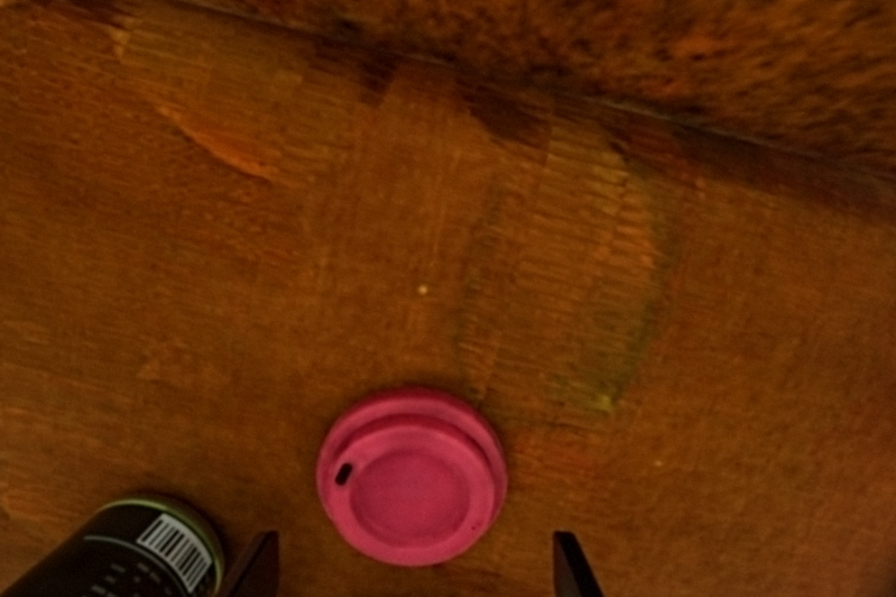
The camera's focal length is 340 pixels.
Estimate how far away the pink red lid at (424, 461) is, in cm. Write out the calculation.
True span ≈ 8.9 cm
Edge pixels: (346, 540), (476, 410)
Span in the image = √((476 - 346)² + (540 - 410)²) = 184 px
Distance = focal length × true span / span in the image = 340 × 8.9 / 184 = 16.4 cm
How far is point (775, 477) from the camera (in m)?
0.19
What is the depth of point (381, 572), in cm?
19.5
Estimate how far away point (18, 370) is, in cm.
17.7
